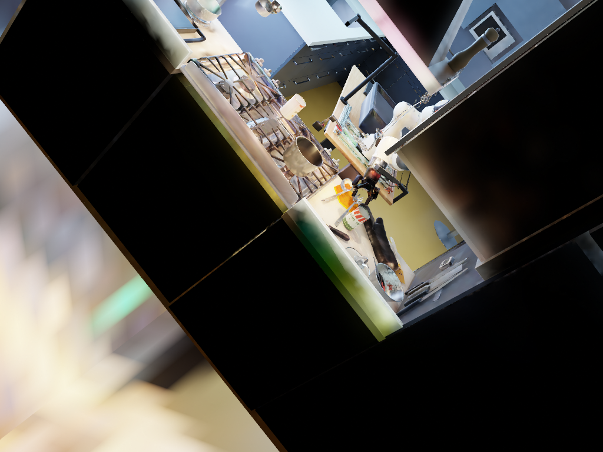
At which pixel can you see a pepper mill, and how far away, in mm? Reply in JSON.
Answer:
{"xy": [468, 55], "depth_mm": 2194}

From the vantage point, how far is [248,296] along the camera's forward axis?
2541 mm

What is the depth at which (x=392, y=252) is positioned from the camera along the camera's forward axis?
273.6 cm

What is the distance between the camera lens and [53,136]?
8.781 ft

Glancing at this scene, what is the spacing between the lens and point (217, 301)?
2623 millimetres

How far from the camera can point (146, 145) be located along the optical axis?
2505mm

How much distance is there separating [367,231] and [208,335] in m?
0.950

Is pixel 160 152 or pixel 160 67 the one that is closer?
pixel 160 67

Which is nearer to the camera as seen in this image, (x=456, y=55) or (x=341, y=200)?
(x=456, y=55)

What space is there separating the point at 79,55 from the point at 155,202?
739mm

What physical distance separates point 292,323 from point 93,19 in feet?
5.263

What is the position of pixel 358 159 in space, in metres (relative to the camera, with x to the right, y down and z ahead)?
(0.339, -0.391, 3.208)

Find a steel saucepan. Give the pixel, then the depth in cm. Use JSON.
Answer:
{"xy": [303, 153], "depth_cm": 252.4}

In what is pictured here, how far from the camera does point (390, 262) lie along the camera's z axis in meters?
2.669

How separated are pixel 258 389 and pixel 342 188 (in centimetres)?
109.9

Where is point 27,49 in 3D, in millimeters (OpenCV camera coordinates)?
(-1285, -831, 2555)

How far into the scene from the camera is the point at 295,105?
2617 mm

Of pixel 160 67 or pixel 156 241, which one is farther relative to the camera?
pixel 156 241

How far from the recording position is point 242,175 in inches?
92.87
